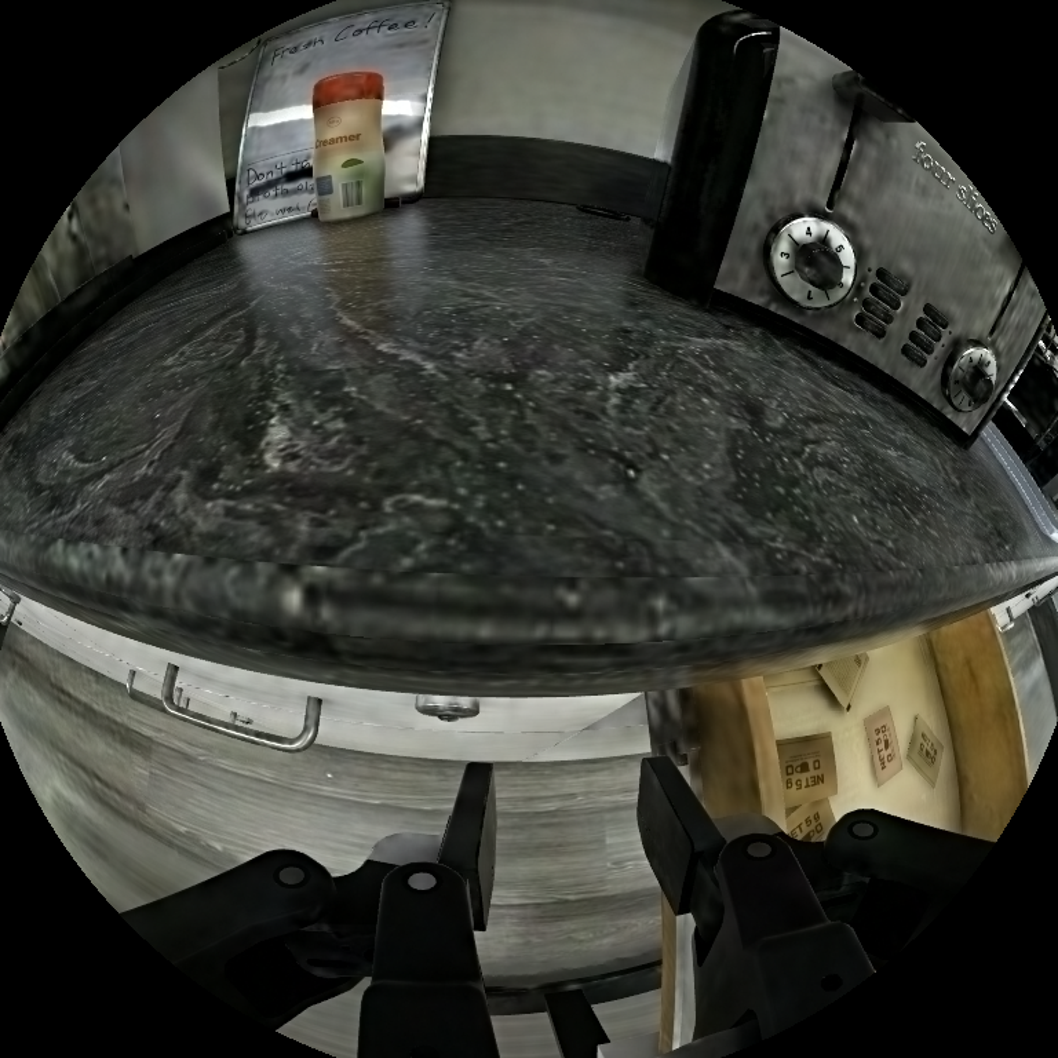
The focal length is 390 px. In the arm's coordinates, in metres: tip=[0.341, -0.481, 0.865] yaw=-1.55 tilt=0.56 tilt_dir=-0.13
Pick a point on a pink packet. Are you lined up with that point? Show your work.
Pink packet: at (891, 756)
Where the gripper would land: (497, 776)
Offset right in the picture: about 0.277 m
Offset up in the picture: about -0.036 m, ignoring height (the point only appears above the landing spot because of the viewpoint)
Picture right, in the arm's axes = (cos(yaw), sin(yaw)) = (cos(-1.55), sin(-1.55)) = (0.021, -1.000)
Picture up, in the arm's axes = (-sin(yaw), cos(yaw)) = (1.000, 0.021)
Move = offset right * picture right + offset up * picture up = 0.277 * (0.021, -1.000) + (-0.036) * (1.000, 0.021) = (-0.030, -0.278) m
New position = tip + move = (0.341, -0.481) + (-0.030, -0.278) = (0.311, -0.759) m
Length of the move = sqrt((-0.030)^2 + (-0.278)^2) = 0.280 m
Lined up (within 0.02 m)? 0.280 >= 0.02, so no
